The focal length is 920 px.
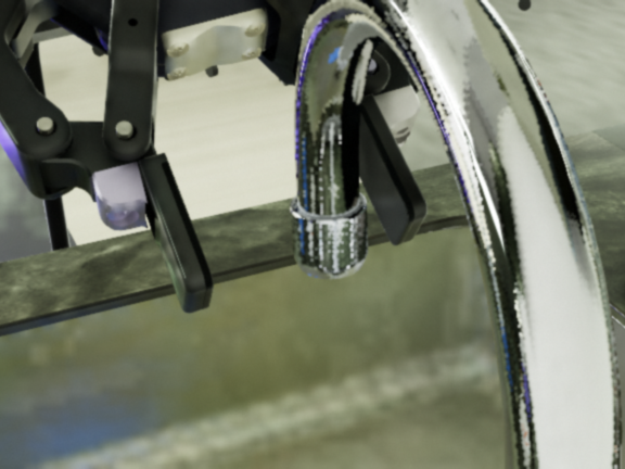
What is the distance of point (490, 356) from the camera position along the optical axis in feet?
2.447

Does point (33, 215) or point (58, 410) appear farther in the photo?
point (33, 215)

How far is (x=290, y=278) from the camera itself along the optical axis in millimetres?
670

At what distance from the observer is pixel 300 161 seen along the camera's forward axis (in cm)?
25.3

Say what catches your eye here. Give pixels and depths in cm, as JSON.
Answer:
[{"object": "faucet spout", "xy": [546, 215], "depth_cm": 13.3}]

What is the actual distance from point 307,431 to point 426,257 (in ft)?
0.530

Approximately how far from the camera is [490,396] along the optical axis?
2.394 ft

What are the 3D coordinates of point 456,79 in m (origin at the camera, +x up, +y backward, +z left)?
(0.024, -0.143, -0.022)

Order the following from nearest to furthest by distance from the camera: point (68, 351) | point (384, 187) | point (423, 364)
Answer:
1. point (384, 187)
2. point (68, 351)
3. point (423, 364)

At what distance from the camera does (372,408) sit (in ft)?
2.375

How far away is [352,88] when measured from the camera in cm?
23.0

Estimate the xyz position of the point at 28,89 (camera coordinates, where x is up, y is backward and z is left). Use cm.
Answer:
(3.7, -23.4, 7.2)

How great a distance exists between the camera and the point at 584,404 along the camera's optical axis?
133 millimetres

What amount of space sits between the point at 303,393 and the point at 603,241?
25.2 centimetres

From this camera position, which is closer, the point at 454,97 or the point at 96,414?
the point at 454,97

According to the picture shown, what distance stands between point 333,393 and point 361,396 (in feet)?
0.076

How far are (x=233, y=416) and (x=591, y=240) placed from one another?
0.590m

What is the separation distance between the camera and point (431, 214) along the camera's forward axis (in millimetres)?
700
